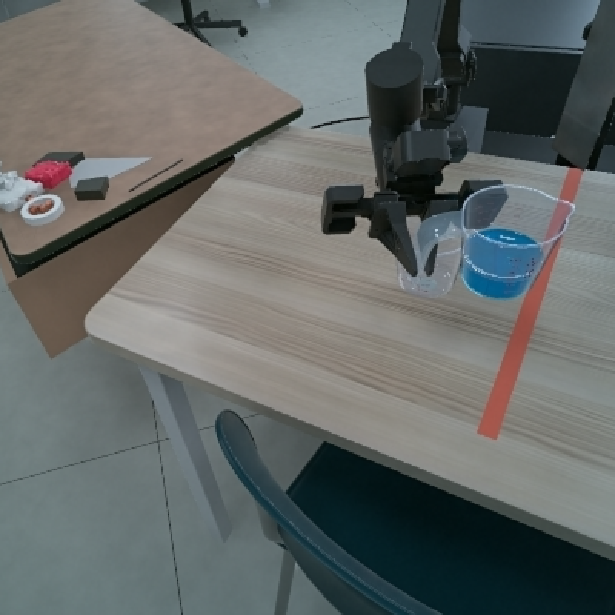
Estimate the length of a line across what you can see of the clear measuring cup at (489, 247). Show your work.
Actual span ≈ 11.3 cm
Endpoints: (482, 296), (498, 186)
Span in pixels = √((498 − 482)² + (296 − 186)²) = 111 px
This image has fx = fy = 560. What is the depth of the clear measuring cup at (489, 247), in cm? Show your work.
Depth = focal length × actual span / span in pixels = 560 × 11.3 / 111 = 57.0 cm
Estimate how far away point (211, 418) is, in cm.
153.1
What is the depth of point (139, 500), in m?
1.392
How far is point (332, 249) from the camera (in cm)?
82.2
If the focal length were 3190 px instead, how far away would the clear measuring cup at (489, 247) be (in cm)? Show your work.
Depth = focal length × actual span / span in pixels = 3190 × 11.3 / 111 = 324.7 cm
